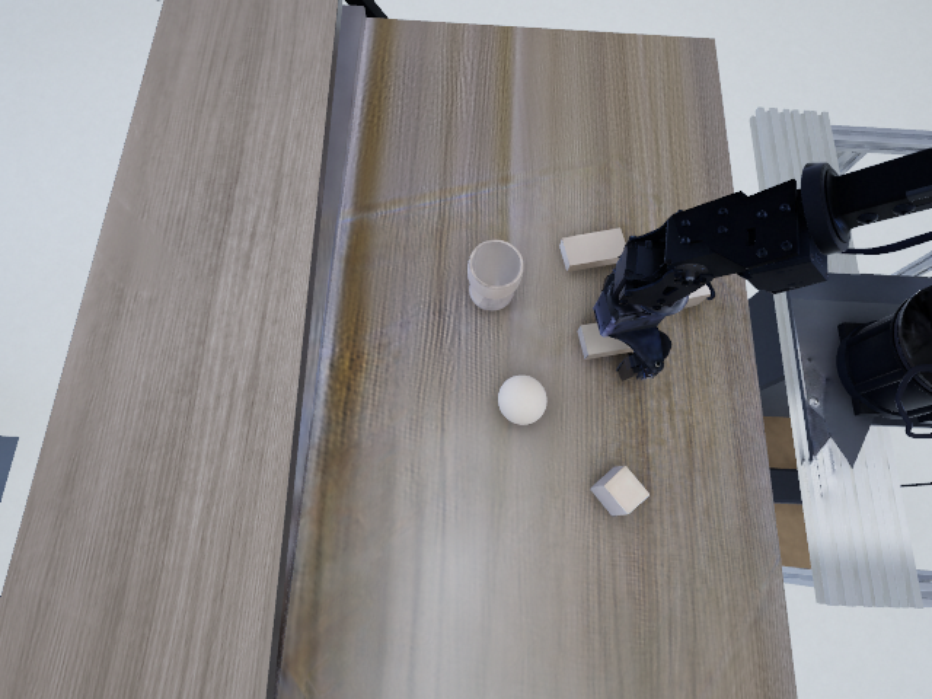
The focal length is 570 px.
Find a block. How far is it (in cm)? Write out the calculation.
Location: (625, 485)
Edges: (605, 474), (634, 509)
Size in pixels = sqrt((634 - 605)**2 + (509 - 474)**2) = 45 px
True size ~ 3.7 cm
Depth = focal length * true size / size in pixels = 570 * 3.7 / 45 = 46.9 cm
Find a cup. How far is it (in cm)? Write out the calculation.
Location: (487, 289)
Edges: (467, 275), (522, 275)
Size in pixels = 522 - 467 = 55 px
True size ~ 4.7 cm
Depth = focal length * true size / size in pixels = 570 * 4.7 / 55 = 48.7 cm
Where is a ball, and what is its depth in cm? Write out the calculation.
Location: (519, 407)
Edges: (505, 382), (540, 417)
Size in pixels = sqrt((540 - 505)**2 + (417 - 382)**2) = 49 px
True size ~ 4.1 cm
Depth = focal length * true size / size in pixels = 570 * 4.1 / 49 = 47.7 cm
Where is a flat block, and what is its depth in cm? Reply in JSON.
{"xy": [599, 249], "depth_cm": 54.6}
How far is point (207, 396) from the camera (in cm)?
36.9
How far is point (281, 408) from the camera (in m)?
0.368
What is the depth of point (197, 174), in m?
0.420
